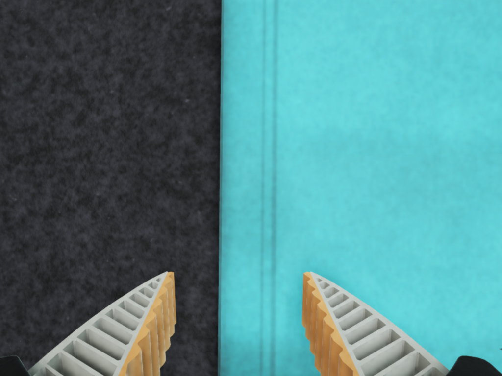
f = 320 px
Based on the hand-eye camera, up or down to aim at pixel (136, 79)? Should be up.
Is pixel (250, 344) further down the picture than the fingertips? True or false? True.
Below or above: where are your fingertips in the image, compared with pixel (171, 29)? The fingertips appear below pixel (171, 29) in the image.
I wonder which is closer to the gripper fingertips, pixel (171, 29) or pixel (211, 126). Pixel (211, 126).
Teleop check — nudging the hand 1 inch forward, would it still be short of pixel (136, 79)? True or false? True.
